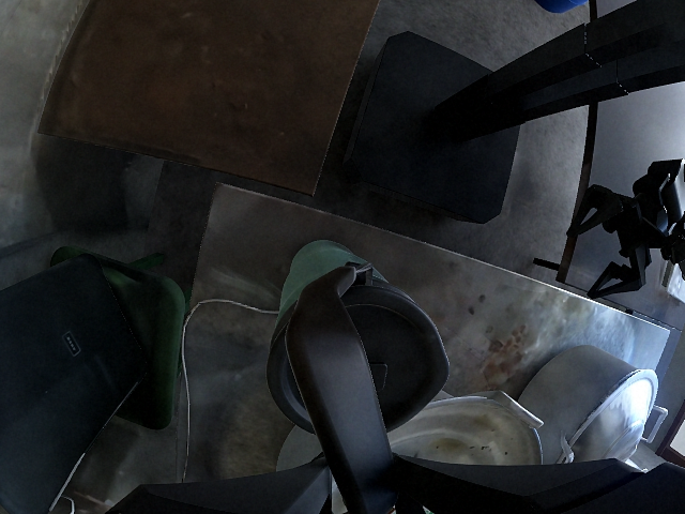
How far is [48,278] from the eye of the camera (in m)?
0.39

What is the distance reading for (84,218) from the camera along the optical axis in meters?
0.70

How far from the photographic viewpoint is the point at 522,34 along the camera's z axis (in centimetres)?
125.4

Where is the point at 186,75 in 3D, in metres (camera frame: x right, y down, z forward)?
(-0.258, -0.300, 0.434)

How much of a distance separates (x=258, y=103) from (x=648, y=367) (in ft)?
3.53

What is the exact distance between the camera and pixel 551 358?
0.46 m

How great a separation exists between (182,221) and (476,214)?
1.15 m

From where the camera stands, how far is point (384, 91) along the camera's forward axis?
0.99 metres

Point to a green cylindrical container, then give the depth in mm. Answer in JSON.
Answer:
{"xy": [333, 342], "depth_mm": 79}

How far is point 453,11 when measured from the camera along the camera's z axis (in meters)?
1.19

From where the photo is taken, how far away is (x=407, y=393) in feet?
0.52

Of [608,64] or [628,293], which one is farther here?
[628,293]

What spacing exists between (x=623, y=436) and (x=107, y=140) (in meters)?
0.94

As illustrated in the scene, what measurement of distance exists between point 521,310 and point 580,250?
38.8 cm

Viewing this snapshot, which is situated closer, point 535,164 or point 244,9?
point 244,9

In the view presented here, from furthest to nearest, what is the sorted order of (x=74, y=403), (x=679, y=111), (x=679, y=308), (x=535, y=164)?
(x=535, y=164)
(x=679, y=308)
(x=679, y=111)
(x=74, y=403)

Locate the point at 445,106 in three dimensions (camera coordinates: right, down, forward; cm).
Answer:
(33.1, -48.2, 92.5)

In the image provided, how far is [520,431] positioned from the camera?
11.58 inches
